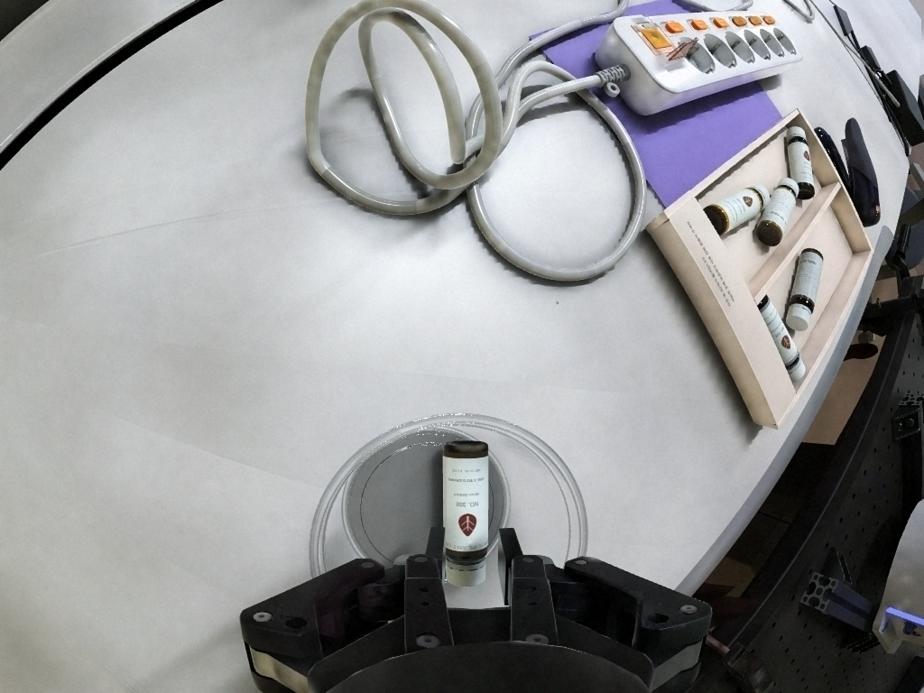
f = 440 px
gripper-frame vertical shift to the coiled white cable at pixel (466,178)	18 cm up
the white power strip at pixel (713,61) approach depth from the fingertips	6 cm
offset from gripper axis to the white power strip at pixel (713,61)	20 cm right, then 33 cm up
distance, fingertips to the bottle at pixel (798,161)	44 cm
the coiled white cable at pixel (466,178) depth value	21 cm
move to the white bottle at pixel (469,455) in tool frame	0 cm left, then 4 cm up, then 2 cm forward
